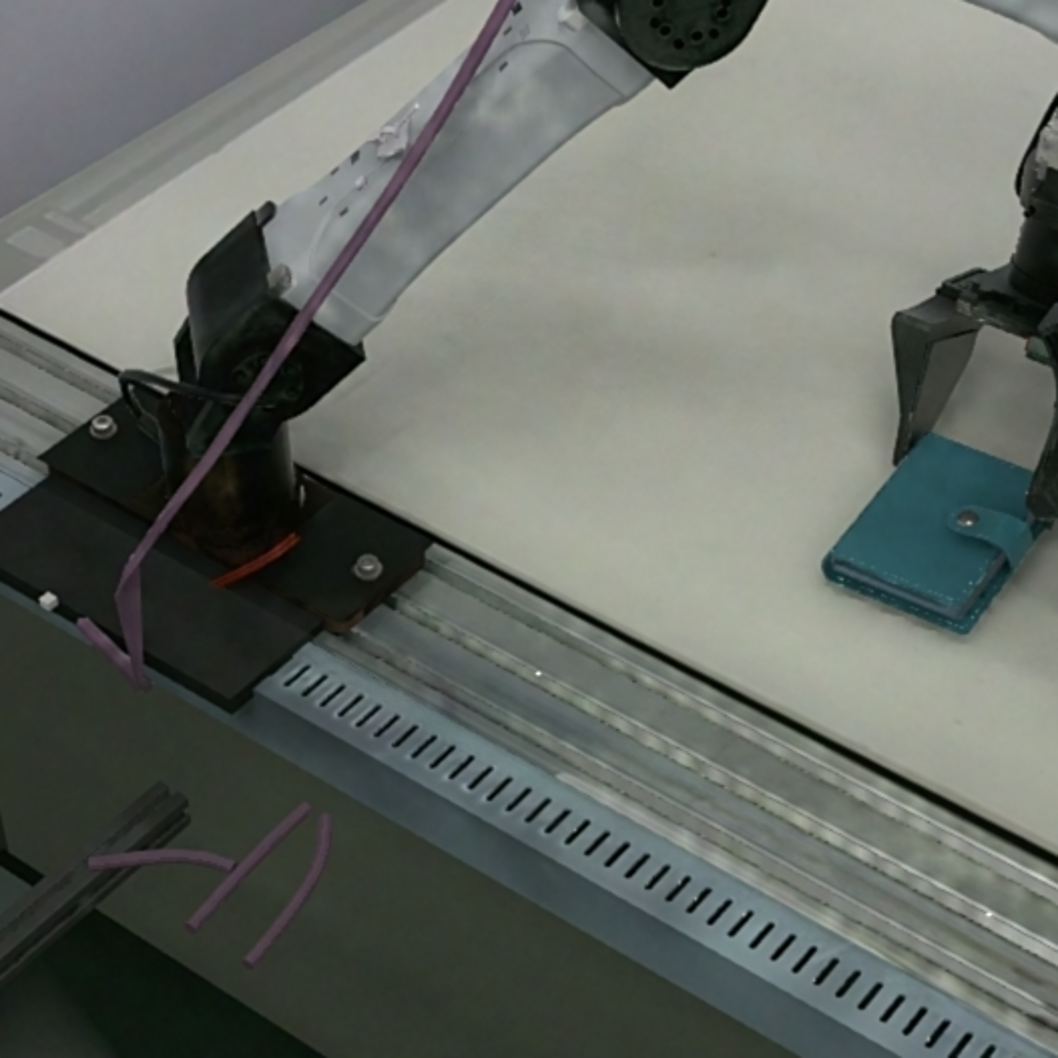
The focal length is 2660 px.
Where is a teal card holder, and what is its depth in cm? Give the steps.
Location: (920, 529)
Endpoints: (879, 489), (1006, 582)
Apparent size = sqrt((1006 - 879)^2 + (582 - 489)^2) = 157 px
Actual size ≈ 7.8 cm
Depth = focal length * actual size / apparent size = 2660 * 7.8 / 157 = 132.2 cm
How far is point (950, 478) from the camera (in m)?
1.323
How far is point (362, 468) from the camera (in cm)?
135.5
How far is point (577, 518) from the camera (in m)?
1.330
